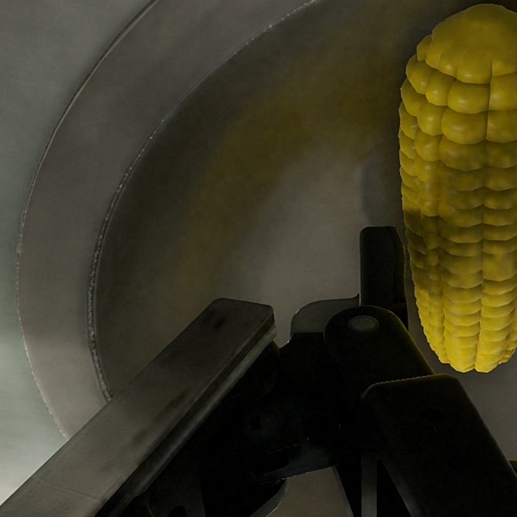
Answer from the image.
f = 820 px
Query: How far across, left or right, is point (312, 138) from the jaws, in cm? Round it. Reply in plain English.
Result: The sideways correction needed to align the end effector with point (312, 138) is 4 centimeters left.
Query: Work out how much the end effector should move sideways and vertically to point at point (258, 283). [cm] Round it. Reply in plain English.
Result: For the TCP to aim directly at point (258, 283), the required in-plane correction is 5 centimeters left and 1 centimeter down.
Query: Fingertips to point (361, 110): how far, in cm? Round it. Reply in plain English.
Result: Right now, point (361, 110) is 4 centimeters from the gripper tips.
